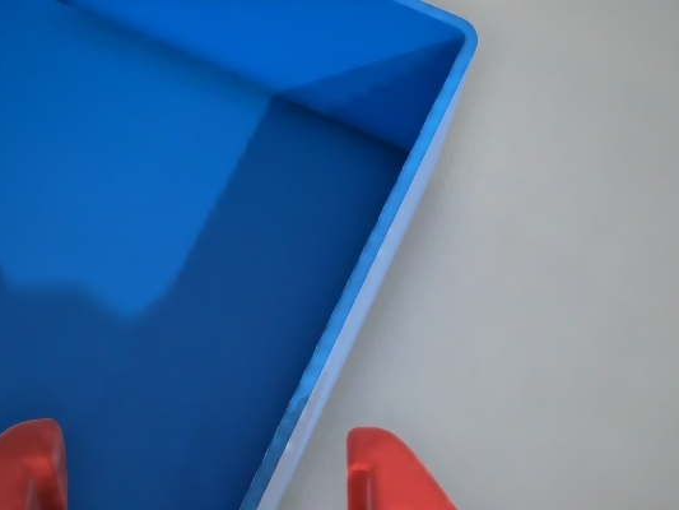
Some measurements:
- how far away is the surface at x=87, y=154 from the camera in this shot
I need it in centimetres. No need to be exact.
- The camera is 16 centimetres from the surface at x=87, y=154.
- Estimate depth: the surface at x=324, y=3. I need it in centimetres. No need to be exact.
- Roughly 13 centimetres.
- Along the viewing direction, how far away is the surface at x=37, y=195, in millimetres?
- The camera is 161 millimetres from the surface at x=37, y=195.
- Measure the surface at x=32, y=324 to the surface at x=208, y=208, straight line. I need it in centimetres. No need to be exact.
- About 3 centimetres apart.
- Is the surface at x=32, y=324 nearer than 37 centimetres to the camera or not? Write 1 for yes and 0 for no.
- 1
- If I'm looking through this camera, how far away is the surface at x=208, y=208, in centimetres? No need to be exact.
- Roughly 16 centimetres.
